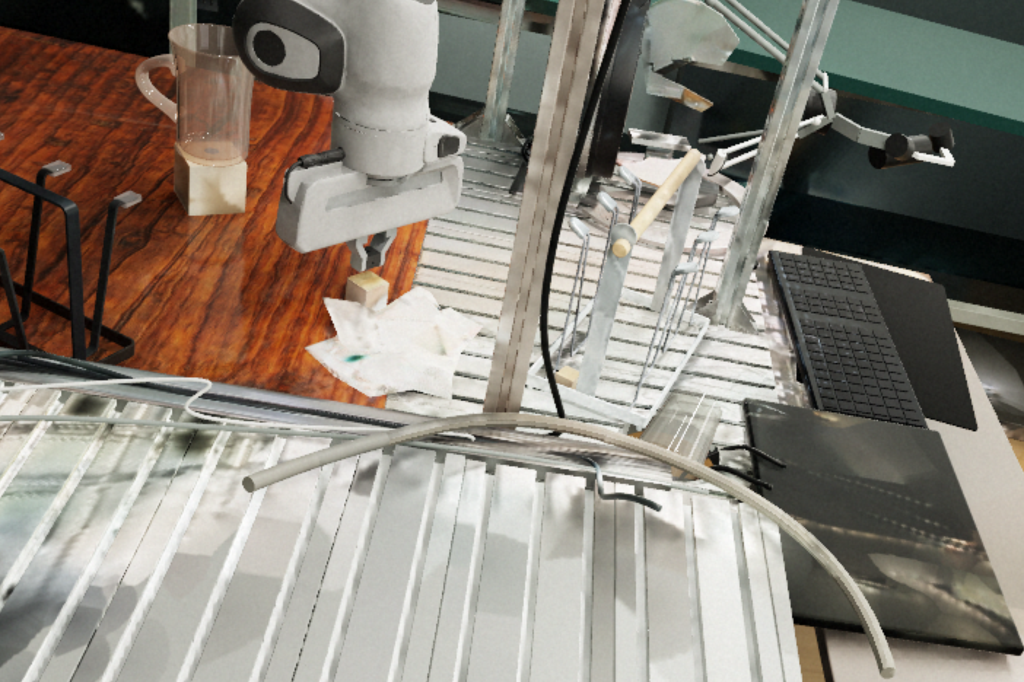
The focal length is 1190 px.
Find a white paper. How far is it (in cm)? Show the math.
Position in the image: (404, 346)
Edge pixels: (329, 313), (455, 367)
Apparent span = √((455 − 329)² + (367 − 313)²) = 137 px
Actual span ≈ 13.6 cm
Distance from the camera = focal length × actual span / apparent span = 1190 × 13.6 / 137 = 118.1 cm
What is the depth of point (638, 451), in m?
0.987
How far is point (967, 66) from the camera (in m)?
2.587
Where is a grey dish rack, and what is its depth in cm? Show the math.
Position in the image: (600, 340)
Edge pixels: (600, 412), (662, 183)
Apparent span = √((662 − 600)² + (412 − 183)²) = 237 px
Actual span ≈ 23.1 cm
Distance from the camera = focal length × actual span / apparent span = 1190 × 23.1 / 237 = 116.0 cm
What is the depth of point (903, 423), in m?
1.286
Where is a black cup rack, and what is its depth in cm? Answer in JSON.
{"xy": [75, 274], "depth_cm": 95.8}
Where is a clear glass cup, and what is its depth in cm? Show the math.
Position in the image: (207, 140)
Edge pixels: (171, 29), (236, 164)
Apparent span = √((236 − 171)² + (164 − 29)²) = 150 px
Actual span ≈ 14.8 cm
Distance from the camera = focal length × actual span / apparent span = 1190 × 14.8 / 150 = 117.4 cm
